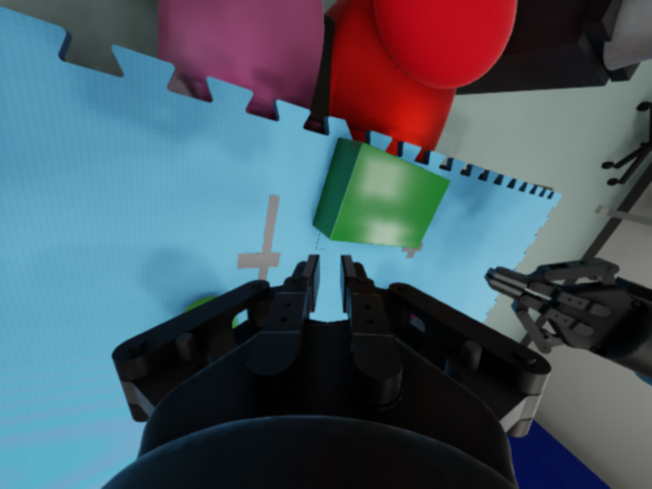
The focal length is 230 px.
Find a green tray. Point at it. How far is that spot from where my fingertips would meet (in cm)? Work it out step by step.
Where the fingertips would meet: pixel (330, 272), depth ≈ 15.4 cm
Green tray: pixel (371, 193), depth ≈ 25.3 cm
Ahead = object depth - fingertip depth = 25.3 - 15.4 = 9.9 cm
Right of the fingertips ≈ 4.7 cm
Down from the fingertips ≈ -7.4 cm
Straight-line distance = √(ahead² + right² + down²) = √(9.9² + 4.7² + (-7.4)²) = 13.2 cm
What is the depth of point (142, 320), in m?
0.240
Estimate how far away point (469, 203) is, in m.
0.433
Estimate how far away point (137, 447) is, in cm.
31.2
